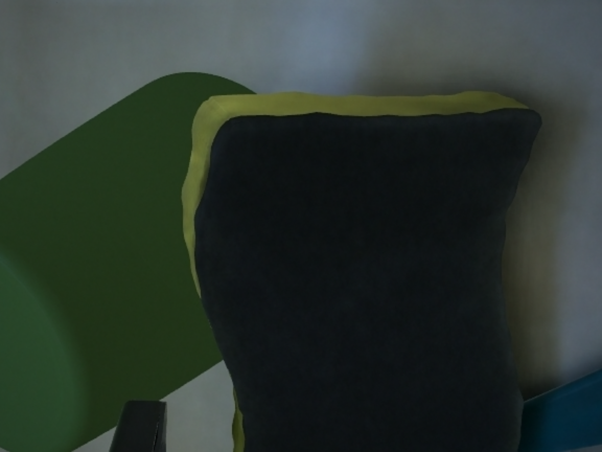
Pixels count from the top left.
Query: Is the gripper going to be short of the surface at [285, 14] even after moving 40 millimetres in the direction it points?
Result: yep
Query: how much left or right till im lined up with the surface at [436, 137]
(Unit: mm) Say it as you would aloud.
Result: right fifteen millimetres
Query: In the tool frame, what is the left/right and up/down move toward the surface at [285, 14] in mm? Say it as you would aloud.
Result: left thirteen millimetres, up seventy-five millimetres
